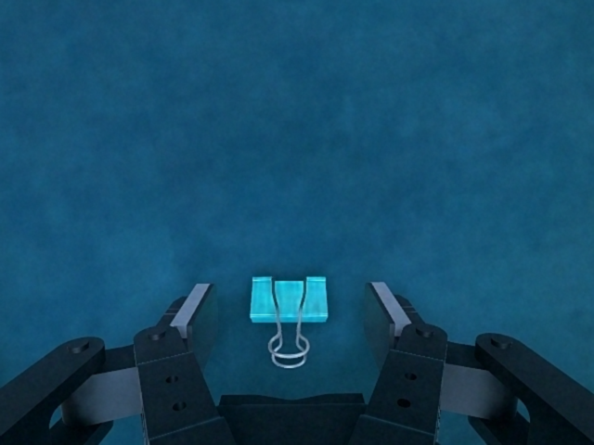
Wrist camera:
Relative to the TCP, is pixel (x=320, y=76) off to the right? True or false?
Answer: True
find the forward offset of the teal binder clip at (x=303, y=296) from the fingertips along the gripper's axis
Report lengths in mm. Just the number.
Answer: 10
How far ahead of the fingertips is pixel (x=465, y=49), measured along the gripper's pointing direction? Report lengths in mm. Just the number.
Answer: 49
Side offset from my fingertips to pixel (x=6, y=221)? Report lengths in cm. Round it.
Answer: left by 12
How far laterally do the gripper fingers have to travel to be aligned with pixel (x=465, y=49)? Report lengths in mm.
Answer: right by 80
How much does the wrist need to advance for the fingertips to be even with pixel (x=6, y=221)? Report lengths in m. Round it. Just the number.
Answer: 0.03
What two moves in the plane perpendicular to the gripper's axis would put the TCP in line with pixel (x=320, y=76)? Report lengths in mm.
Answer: right by 14, then up by 91
